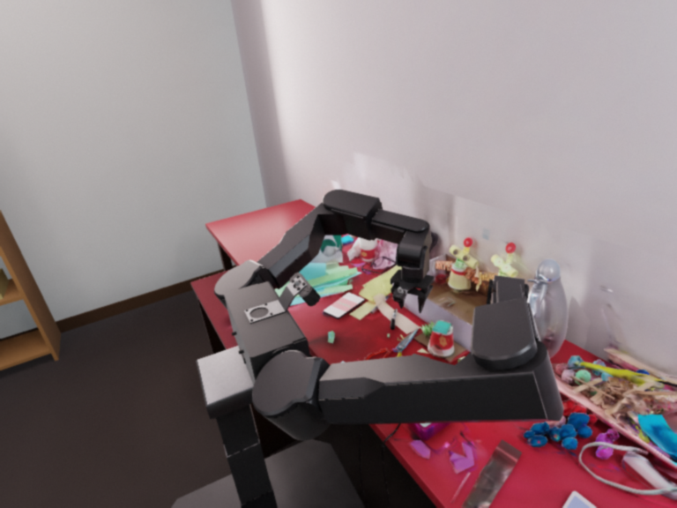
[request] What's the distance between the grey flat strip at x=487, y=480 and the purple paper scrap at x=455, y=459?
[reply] roughly 2.8 inches
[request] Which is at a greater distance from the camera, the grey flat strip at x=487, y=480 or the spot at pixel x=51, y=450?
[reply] the spot at pixel x=51, y=450
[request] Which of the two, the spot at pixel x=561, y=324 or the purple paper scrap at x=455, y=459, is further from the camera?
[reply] the spot at pixel x=561, y=324
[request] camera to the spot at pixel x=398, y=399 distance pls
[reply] roughly 22.0 inches
